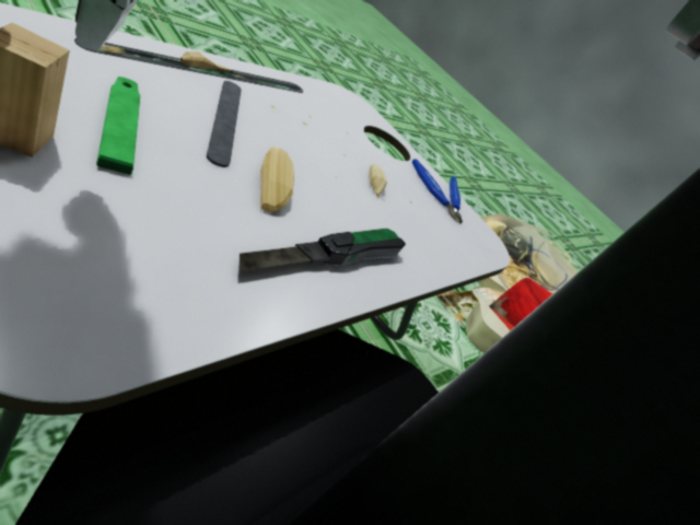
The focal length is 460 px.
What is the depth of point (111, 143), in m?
0.495
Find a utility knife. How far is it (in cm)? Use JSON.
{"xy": [381, 240], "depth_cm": 63.0}
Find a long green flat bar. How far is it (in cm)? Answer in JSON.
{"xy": [124, 102], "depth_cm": 56.0}
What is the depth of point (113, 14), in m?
0.365
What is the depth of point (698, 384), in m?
0.188
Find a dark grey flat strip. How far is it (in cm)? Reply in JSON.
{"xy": [228, 95], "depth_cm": 73.0}
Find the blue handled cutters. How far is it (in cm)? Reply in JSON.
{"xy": [426, 179], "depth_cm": 90.6}
